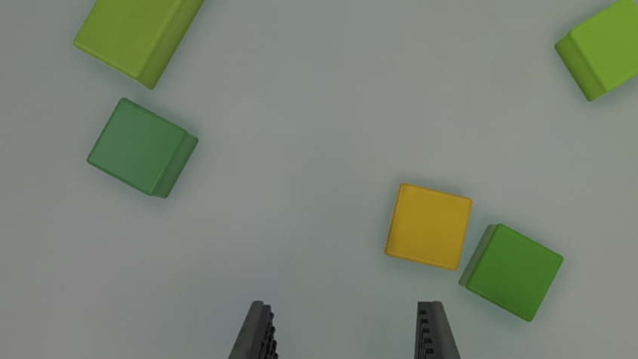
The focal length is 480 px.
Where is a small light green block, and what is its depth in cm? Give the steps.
Pixel: (592, 47)
Edges: (590, 17), (628, 79)
Size in the image = √((628 − 590)² + (79 − 17)²) = 73 px
Physical size ≈ 2.9 cm
Distance from the camera = focal length × physical size ÷ size in the image = 480 × 2.9 ÷ 73 = 19.1 cm
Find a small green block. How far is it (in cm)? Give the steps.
Pixel: (161, 152)
Edges: (124, 183), (160, 116)
Size in the image = √((160 − 124)² + (183 − 116)²) = 76 px
Physical size ≈ 2.9 cm
Distance from the camera = focal length × physical size ÷ size in the image = 480 × 2.9 ÷ 76 = 18.3 cm
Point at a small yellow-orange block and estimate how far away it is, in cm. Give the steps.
Pixel: (429, 231)
Edges: (389, 217), (465, 235)
Size in the image = √((465 − 389)² + (235 − 217)²) = 78 px
Physical size ≈ 3.0 cm
Distance from the camera = focal length × physical size ÷ size in the image = 480 × 3.0 ÷ 78 = 18.5 cm
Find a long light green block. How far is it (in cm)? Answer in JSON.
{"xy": [117, 29], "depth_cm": 18.6}
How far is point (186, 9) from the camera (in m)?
0.19
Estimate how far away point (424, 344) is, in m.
0.13
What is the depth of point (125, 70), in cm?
18.5
